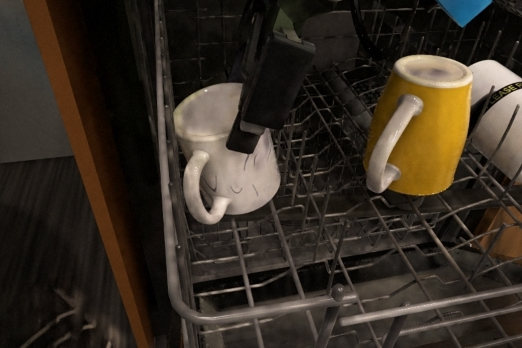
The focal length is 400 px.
The yellow mug at [432, 113] width in metres? Return JSON.
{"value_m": 0.081}
Measure the dishwasher rack at [338, 25] to the yellow mug at [432, 113], straight line. In metres, please. Return JSON.
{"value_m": 0.305}
What is the maximum extent of the yellow mug at [432, 113] in metres? Return JSON.
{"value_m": 0.127}
What's the depth of the dishwasher rack at [338, 25] in this frame in metres? Return JSON.
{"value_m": 0.590}
